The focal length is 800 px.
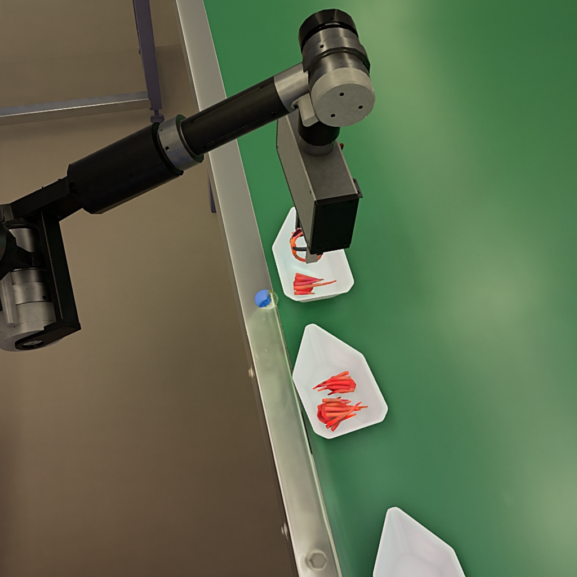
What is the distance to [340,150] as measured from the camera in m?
0.800

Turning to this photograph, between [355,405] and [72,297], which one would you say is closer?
[72,297]

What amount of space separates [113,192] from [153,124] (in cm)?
7.2

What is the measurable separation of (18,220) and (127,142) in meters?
0.138

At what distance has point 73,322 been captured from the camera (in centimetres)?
73.6

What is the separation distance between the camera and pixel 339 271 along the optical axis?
0.950m

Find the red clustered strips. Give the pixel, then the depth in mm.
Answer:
[331, 413], 842 mm

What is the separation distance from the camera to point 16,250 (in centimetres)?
70.0

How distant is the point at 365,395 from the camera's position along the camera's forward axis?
34.16 inches

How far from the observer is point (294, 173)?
829 millimetres

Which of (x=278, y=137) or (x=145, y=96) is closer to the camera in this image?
(x=278, y=137)

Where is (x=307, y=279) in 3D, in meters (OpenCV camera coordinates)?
(0.023, -0.010, 0.944)

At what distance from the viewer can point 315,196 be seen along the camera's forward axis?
0.766 meters

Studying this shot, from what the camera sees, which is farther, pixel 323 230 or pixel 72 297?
pixel 323 230

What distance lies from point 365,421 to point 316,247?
7.73 inches

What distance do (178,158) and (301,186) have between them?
15.2cm

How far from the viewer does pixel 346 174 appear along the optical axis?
78.3 cm

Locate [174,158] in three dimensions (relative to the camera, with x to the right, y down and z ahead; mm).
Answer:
(-100, -115, 705)
